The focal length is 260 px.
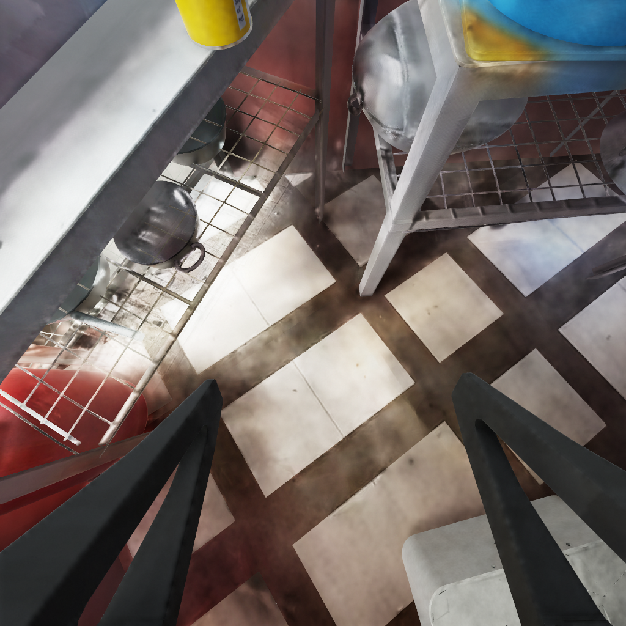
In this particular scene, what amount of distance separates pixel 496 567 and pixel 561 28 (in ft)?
2.874

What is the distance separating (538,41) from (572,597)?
1.345ft

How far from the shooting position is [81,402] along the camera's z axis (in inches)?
24.78

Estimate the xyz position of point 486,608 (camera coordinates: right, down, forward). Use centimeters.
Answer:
(35.3, 60.0, 53.0)

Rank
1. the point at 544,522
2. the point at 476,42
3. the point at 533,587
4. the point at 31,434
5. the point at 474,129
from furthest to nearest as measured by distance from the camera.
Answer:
the point at 544,522 > the point at 31,434 > the point at 474,129 > the point at 476,42 > the point at 533,587

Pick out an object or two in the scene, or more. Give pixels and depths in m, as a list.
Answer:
- cutting board (492, 34): 0.255 m
- metal pot (142, 232): 0.521 m

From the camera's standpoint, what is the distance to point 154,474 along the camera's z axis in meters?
0.060

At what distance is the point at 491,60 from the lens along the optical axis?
256 mm

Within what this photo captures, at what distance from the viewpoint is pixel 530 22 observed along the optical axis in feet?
0.821

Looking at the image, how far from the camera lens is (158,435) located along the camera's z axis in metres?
0.067

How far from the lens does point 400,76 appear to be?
442mm

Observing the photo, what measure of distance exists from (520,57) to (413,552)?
37.52 inches

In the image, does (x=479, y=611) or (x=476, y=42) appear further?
(x=479, y=611)

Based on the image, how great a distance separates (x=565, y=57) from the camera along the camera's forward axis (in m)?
0.251

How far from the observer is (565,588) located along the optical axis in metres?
0.067

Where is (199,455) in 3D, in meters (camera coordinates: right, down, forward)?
(-0.037, 0.046, 0.084)
